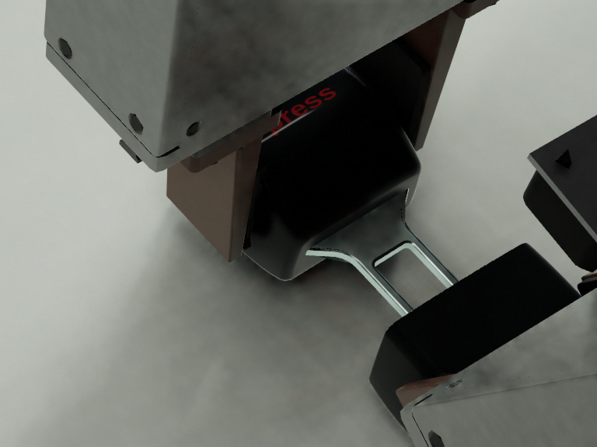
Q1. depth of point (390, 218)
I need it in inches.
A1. 27.0 inches

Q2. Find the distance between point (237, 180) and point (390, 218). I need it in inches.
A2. 2.2 inches

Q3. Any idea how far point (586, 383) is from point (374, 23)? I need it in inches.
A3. 6.1 inches

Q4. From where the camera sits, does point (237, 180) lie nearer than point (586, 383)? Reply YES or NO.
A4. NO

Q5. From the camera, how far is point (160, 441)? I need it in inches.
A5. 25.9 inches

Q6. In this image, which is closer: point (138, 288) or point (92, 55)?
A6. point (92, 55)

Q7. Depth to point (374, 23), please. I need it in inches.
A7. 24.3 inches

